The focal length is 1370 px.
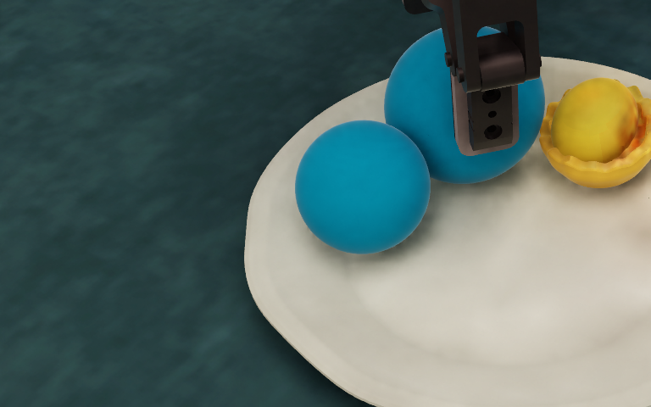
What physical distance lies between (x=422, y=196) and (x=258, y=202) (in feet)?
0.22

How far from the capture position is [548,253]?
51.1 centimetres

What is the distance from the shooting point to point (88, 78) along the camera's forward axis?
0.63 m

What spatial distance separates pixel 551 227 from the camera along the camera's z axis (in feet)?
1.71

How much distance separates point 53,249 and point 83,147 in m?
0.06

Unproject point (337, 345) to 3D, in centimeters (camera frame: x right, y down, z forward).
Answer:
(0.4, 4.9, 47.3)

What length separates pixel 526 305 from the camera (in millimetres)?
493

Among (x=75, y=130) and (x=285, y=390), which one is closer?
(x=285, y=390)

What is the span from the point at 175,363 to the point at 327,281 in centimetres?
6.3

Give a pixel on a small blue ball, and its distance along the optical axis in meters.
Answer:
[374, 167], 0.488 meters

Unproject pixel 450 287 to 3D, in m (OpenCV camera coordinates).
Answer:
(0.046, 0.031, 0.504)

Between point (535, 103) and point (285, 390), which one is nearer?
point (285, 390)

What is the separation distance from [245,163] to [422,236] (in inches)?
3.57

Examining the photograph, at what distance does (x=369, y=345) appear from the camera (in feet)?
1.57

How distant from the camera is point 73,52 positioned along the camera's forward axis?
0.65 m

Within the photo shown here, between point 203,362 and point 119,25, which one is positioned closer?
point 203,362

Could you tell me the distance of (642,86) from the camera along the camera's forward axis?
55.5cm

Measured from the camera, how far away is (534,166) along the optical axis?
548 mm
